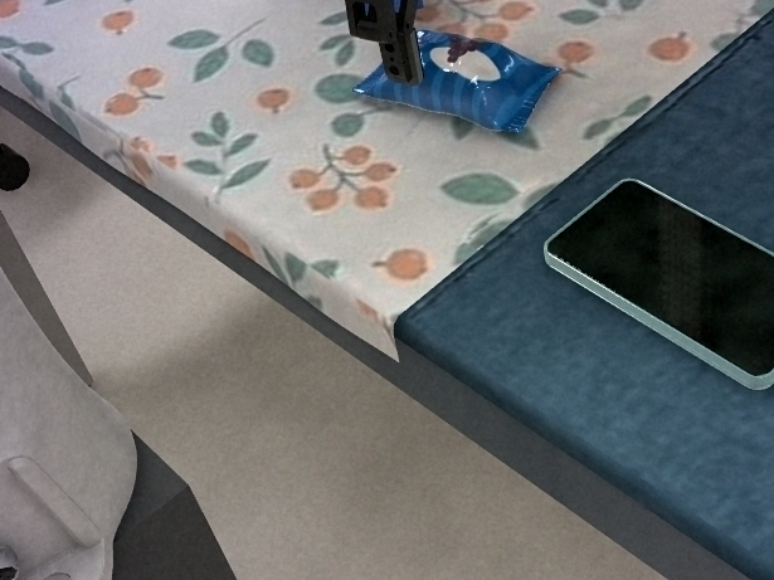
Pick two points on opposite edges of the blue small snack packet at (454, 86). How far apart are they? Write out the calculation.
True size ~ 5.1 cm
Edges: (447, 114), (468, 37)
Size in pixels = sqrt((468 - 447)**2 + (114 - 37)**2) = 80 px
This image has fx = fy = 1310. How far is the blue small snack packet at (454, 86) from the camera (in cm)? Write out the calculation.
Distance from the camera = focal length * true size / size in pixels = 1310 * 5.1 / 80 = 83.5 cm
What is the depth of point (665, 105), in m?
0.810
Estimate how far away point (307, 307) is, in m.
0.821
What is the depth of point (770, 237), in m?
0.726
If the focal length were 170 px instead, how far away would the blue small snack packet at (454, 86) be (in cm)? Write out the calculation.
Distance from the camera = focal length * true size / size in pixels = 170 * 5.1 / 80 = 10.8 cm
